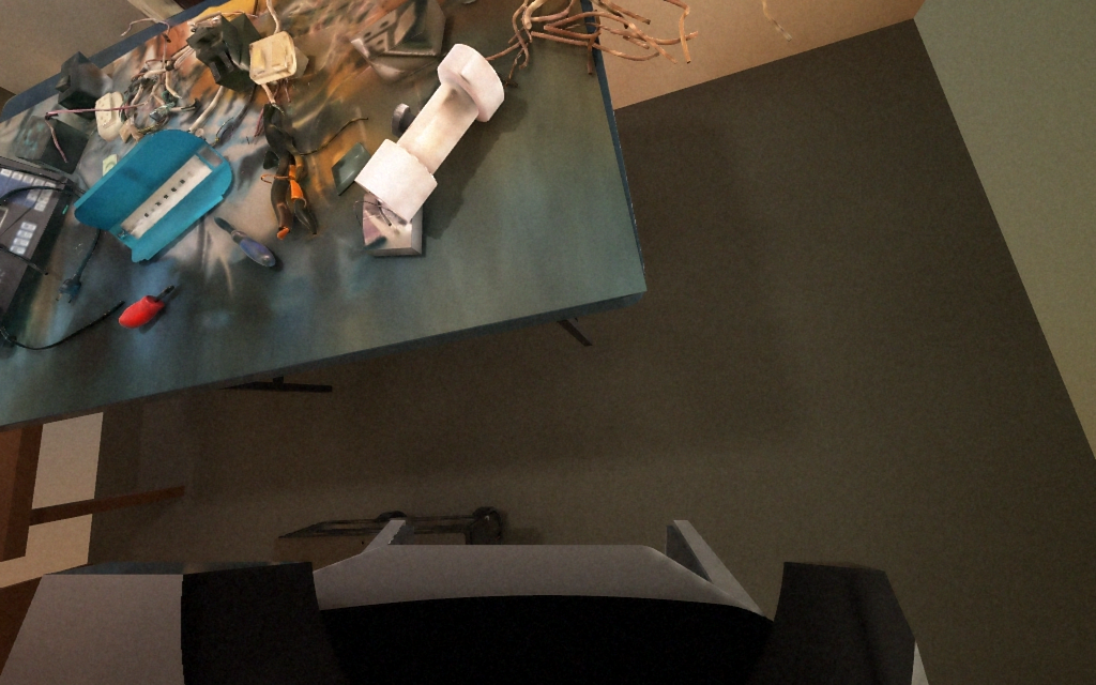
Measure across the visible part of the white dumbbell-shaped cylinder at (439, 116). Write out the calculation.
Actual size ≈ 19.1 cm
Edge pixels: (376, 198), (484, 59)
Apparent size = sqrt((484 - 376)^2 + (198 - 59)^2) = 176 px
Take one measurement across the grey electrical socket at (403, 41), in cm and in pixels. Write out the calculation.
Actual size ≈ 12.3 cm
Edge pixels: (368, 64), (444, 15)
Apparent size = sqrt((444 - 368)^2 + (64 - 15)^2) = 90 px
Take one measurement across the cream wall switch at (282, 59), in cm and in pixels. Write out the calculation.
Actual size ≈ 8.8 cm
Edge pixels: (249, 46), (305, 68)
Apparent size = sqrt((305 - 249)^2 + (68 - 46)^2) = 60 px
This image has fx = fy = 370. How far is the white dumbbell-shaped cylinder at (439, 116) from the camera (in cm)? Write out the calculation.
Depth = focal length * actual size / apparent size = 370 * 19.1 / 176 = 40.2 cm
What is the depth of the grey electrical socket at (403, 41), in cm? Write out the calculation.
Depth = focal length * actual size / apparent size = 370 * 12.3 / 90 = 50.6 cm
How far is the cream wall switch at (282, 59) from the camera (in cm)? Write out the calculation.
Depth = focal length * actual size / apparent size = 370 * 8.8 / 60 = 54.3 cm
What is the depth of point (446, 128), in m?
0.415
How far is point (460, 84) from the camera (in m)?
0.406
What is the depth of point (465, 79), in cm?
39.9
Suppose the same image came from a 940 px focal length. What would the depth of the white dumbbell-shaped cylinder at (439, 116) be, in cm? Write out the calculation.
Depth = focal length * actual size / apparent size = 940 * 19.1 / 176 = 102.0 cm
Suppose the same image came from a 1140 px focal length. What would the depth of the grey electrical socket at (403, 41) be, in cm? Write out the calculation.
Depth = focal length * actual size / apparent size = 1140 * 12.3 / 90 = 155.8 cm
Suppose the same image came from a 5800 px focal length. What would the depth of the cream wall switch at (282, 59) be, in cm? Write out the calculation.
Depth = focal length * actual size / apparent size = 5800 * 8.8 / 60 = 850.7 cm
